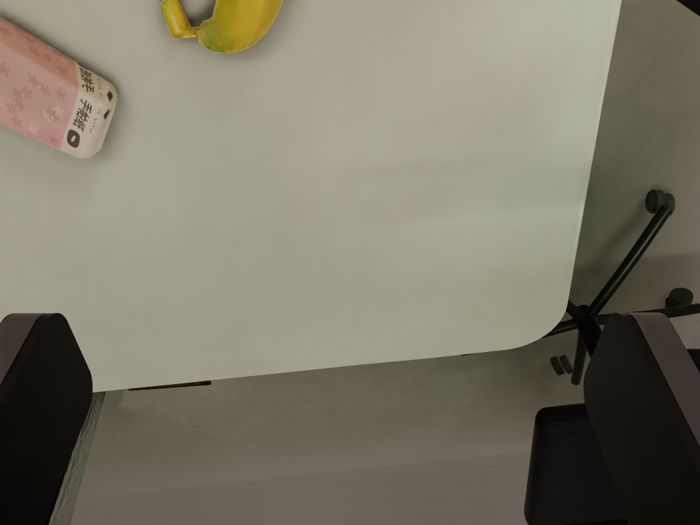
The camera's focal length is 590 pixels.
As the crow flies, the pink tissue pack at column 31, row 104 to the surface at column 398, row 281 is 0.29 metres.
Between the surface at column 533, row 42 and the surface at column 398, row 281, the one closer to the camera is the surface at column 533, row 42.
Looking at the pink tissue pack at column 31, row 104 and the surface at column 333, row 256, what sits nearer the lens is the pink tissue pack at column 31, row 104.
